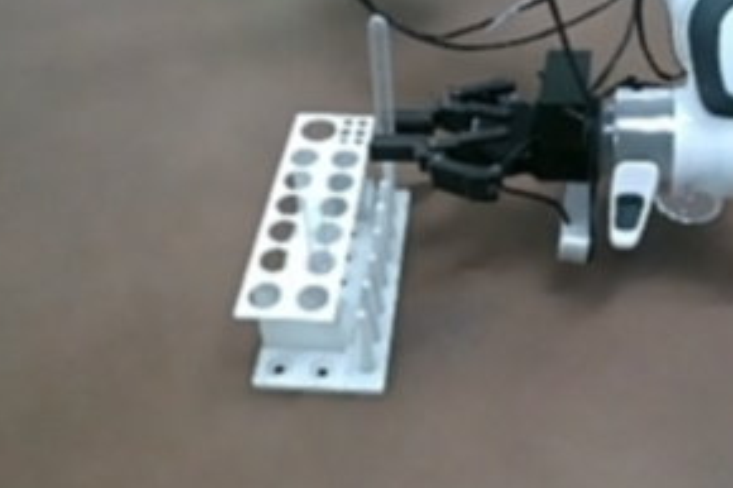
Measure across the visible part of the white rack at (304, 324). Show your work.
Physical size ≈ 23.8 cm
Edges: (304, 391), (340, 116)
Size in pixels = √((340 − 304)² + (391 − 116)²) = 277 px
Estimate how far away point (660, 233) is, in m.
0.768
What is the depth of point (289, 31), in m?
0.979
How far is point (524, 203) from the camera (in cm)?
78.7
